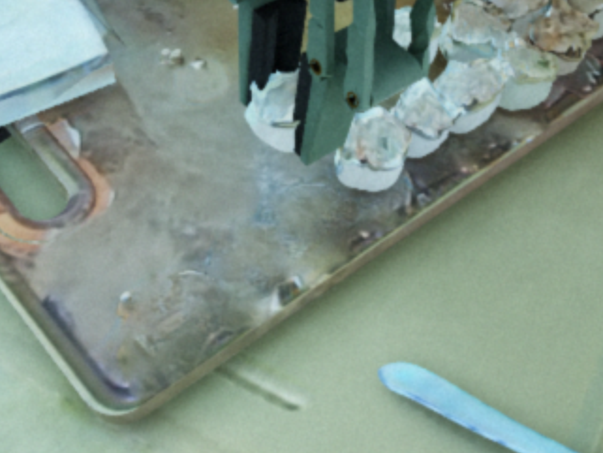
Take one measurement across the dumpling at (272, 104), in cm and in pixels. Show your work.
Physical size ≈ 3.0 cm
Opposite edges: (272, 75), (272, 146)
Size in the image = 146 - 75 = 71 px
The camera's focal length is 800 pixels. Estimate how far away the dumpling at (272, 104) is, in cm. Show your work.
Distance = focal length * physical size / size in the image = 800 * 3.0 / 71 = 33.8 cm
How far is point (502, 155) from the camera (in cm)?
39.4
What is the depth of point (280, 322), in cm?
35.3
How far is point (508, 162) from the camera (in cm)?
40.1
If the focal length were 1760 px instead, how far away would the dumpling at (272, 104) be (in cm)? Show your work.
Distance = focal length * physical size / size in the image = 1760 * 3.0 / 71 = 74.4 cm
